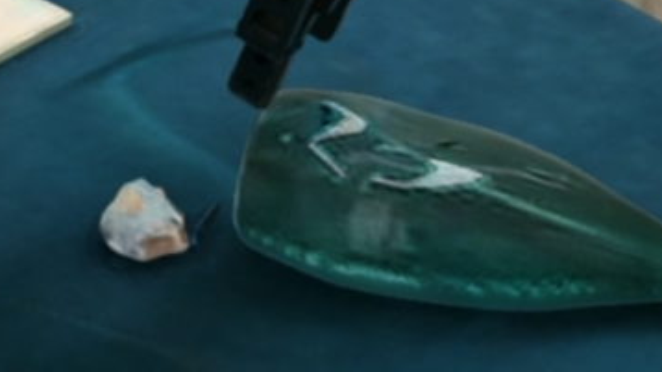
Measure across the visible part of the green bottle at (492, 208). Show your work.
Actual size ≈ 8.3 cm
Opposite edges: (468, 306), (511, 137)
Apparent size = √((511 - 468)² + (306 - 137)²) = 174 px
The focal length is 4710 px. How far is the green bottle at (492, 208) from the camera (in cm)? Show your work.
Depth = focal length × actual size / apparent size = 4710 × 8.3 / 174 = 224.7 cm
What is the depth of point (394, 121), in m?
2.233
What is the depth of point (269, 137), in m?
2.218
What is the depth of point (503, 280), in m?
2.208
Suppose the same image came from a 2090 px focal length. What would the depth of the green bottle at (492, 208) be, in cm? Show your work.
Depth = focal length × actual size / apparent size = 2090 × 8.3 / 174 = 99.7 cm
